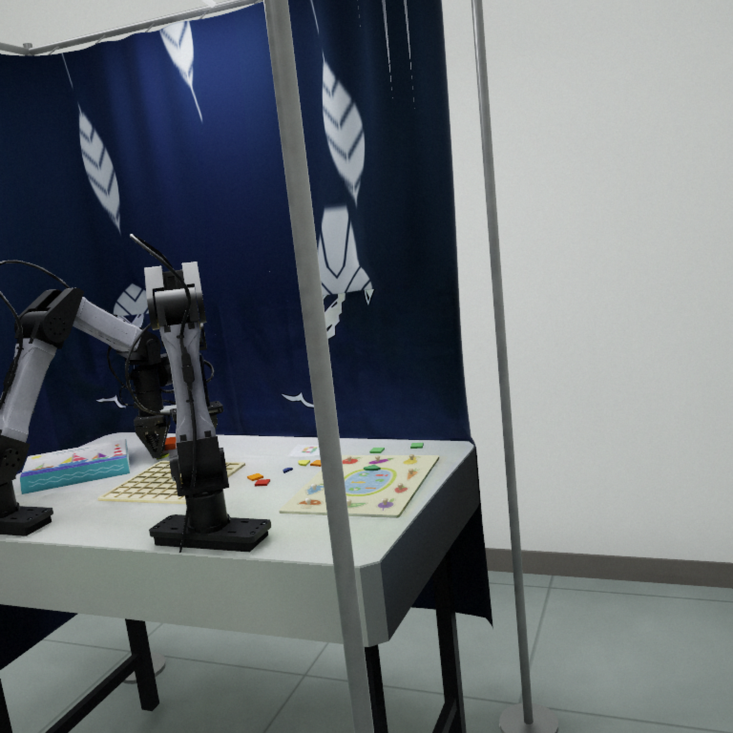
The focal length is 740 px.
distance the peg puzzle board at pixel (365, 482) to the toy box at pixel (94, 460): 0.64 metres
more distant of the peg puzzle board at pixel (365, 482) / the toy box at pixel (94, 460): the toy box
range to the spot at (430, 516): 1.30 metres
